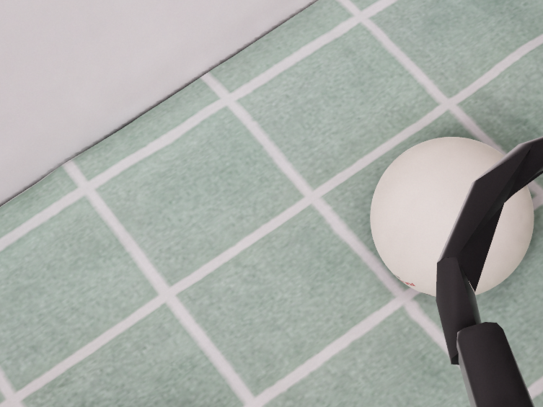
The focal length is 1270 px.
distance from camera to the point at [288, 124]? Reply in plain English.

35.9cm.

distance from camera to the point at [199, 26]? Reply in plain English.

36.1cm.

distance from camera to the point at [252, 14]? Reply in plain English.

37.3cm.

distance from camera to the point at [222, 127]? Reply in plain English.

36.0cm.

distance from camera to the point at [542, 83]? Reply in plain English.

35.9cm.

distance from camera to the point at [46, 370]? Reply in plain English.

32.9cm.

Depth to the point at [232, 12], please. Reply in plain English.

36.6cm from the camera.

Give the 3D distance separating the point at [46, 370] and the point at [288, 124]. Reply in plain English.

My estimate is 9.6cm.

